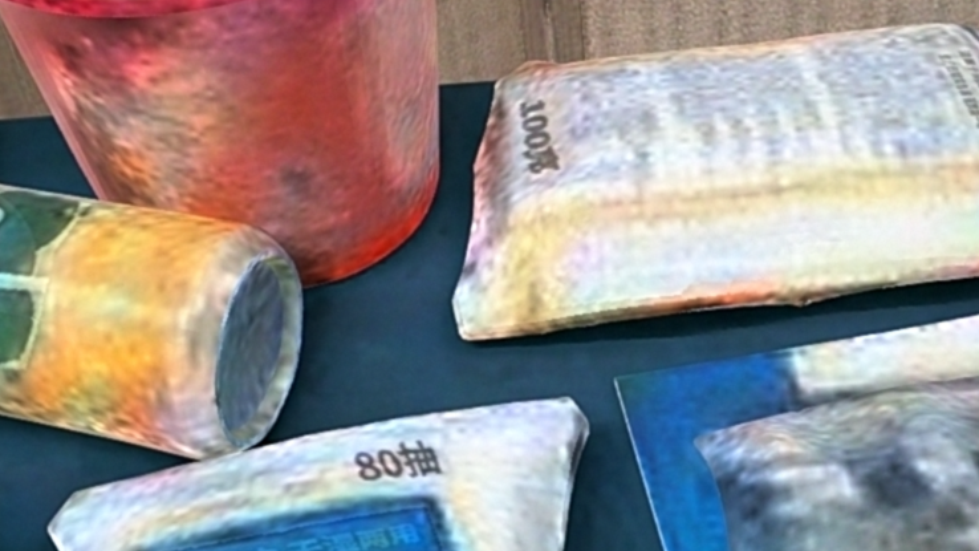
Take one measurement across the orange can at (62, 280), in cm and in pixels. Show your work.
Actual size ≈ 5.1 cm
Edges: (39, 421), (76, 196)
Apparent size = √((76 − 39)² + (421 − 196)²) = 228 px
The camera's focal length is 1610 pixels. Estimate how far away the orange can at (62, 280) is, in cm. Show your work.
Distance = focal length × actual size ÷ apparent size = 1610 × 5.1 ÷ 228 = 36.0 cm
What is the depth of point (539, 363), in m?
0.387
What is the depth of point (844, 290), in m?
0.380
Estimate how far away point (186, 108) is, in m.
0.359
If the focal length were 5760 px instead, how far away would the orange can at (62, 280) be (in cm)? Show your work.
Distance = focal length × actual size ÷ apparent size = 5760 × 5.1 ÷ 228 = 128.8 cm
